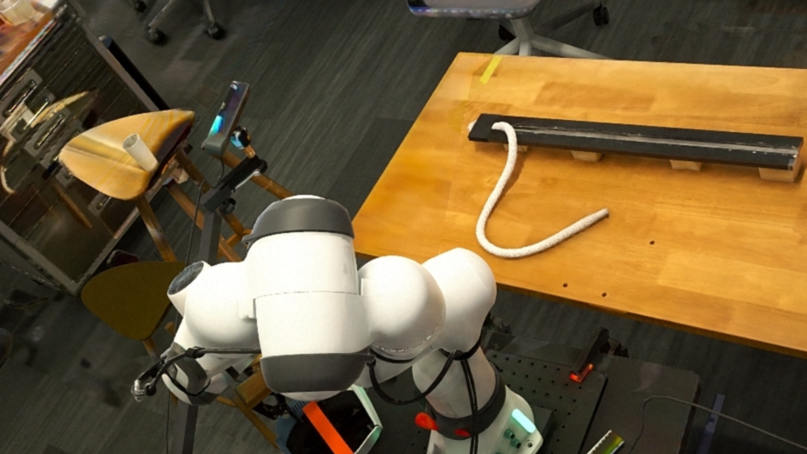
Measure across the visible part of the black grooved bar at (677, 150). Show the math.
Physical size ≈ 67.2 cm
Endpoints: (468, 135), (800, 160)
Apparent size = √((800 - 468)² + (160 - 135)²) = 333 px
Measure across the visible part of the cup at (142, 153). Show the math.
Physical size ≈ 11.2 cm
Endpoints: (126, 137), (157, 168)
Apparent size = √((157 - 126)² + (168 - 137)²) = 44 px
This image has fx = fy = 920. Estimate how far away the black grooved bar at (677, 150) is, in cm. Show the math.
Depth = focal length · physical size / apparent size = 920 · 67.2 / 333 = 185.7 cm
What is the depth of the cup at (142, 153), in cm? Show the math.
Depth = focal length · physical size / apparent size = 920 · 11.2 / 44 = 234.2 cm
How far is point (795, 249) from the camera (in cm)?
154.9
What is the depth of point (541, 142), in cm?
186.4
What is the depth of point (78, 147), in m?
2.744
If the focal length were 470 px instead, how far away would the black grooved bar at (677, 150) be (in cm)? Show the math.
Depth = focal length · physical size / apparent size = 470 · 67.2 / 333 = 94.8 cm
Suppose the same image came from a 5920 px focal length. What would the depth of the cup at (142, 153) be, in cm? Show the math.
Depth = focal length · physical size / apparent size = 5920 · 11.2 / 44 = 1506.9 cm
